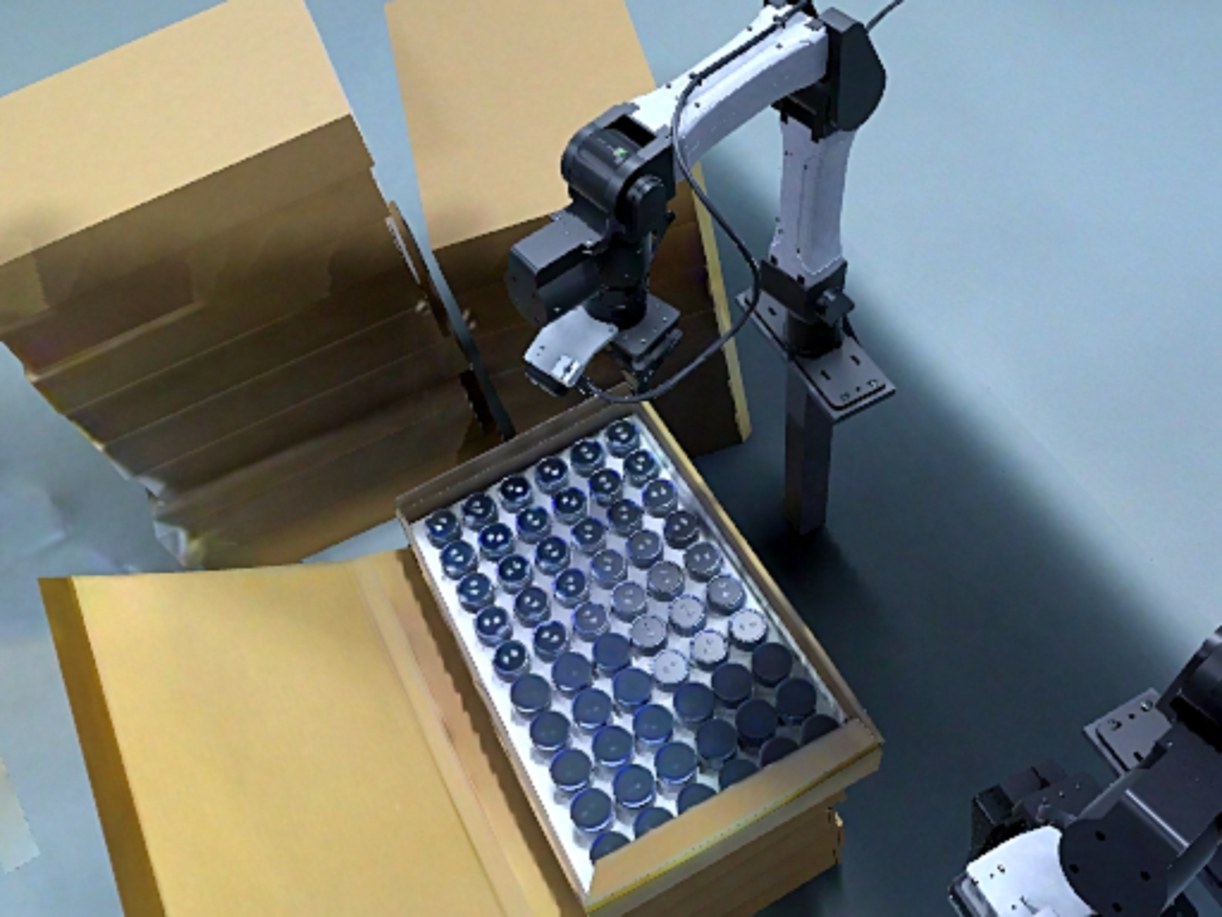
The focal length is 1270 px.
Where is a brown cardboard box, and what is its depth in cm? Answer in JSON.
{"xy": [819, 794], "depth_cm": 117.9}
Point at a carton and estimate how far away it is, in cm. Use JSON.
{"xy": [75, 182], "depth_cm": 144.9}
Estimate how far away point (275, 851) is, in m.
1.088
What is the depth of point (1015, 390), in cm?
183.3
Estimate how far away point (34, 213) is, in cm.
143.4
